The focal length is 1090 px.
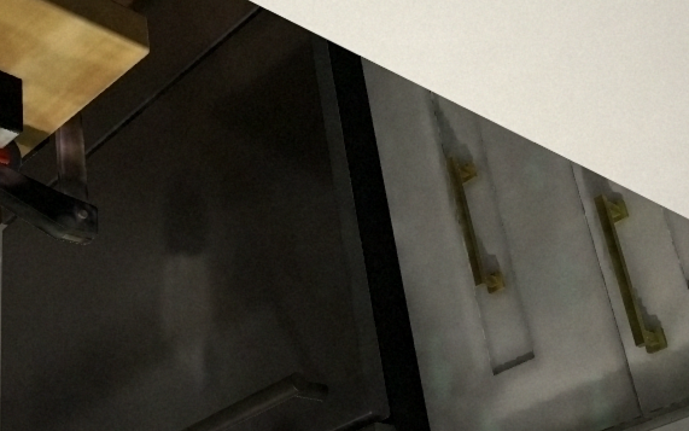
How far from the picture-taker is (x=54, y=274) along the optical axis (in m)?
1.626

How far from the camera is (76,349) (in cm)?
152.8

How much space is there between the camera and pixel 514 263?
3.581 ft

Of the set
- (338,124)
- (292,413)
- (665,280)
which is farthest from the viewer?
(338,124)

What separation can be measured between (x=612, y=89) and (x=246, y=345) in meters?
0.914

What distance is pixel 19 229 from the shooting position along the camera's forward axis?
1747 millimetres

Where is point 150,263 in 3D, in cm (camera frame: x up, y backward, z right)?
(-6.4, -144.4, -25.9)

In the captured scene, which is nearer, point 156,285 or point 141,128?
point 156,285

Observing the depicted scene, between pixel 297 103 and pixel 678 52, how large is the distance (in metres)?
0.942

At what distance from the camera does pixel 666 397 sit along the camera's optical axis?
3.077ft

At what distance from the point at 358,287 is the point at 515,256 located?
6.86 inches

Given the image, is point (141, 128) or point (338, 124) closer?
point (338, 124)

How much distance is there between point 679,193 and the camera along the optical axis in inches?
18.36

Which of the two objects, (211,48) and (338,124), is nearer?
(338,124)

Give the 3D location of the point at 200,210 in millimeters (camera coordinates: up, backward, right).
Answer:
(6, -1388, -184)

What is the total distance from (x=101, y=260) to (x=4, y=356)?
0.282m

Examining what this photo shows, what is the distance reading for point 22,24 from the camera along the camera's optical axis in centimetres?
59.7

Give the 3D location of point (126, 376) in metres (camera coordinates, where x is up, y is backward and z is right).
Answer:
(-0.211, -1.421, -0.287)

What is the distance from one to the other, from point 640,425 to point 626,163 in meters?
0.594

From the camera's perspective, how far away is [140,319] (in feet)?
4.686

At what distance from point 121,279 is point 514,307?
0.624 meters

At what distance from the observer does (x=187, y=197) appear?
1.417 m

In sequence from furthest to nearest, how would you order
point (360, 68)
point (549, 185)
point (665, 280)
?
point (360, 68) > point (549, 185) > point (665, 280)
